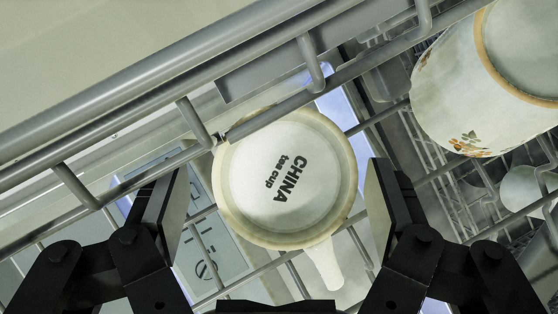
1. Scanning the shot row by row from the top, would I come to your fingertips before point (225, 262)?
Yes.
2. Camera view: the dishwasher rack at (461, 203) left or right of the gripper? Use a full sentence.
To line up with the dishwasher rack at (461, 203), the gripper must shift right.
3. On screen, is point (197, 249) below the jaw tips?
Yes.
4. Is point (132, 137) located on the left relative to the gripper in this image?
yes
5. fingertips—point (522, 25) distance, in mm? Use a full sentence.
Point (522, 25) lies roughly 109 millimeters from the fingertips.
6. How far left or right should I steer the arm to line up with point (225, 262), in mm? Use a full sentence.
The TCP must translate sideways to align with point (225, 262), by 73 millimeters left.
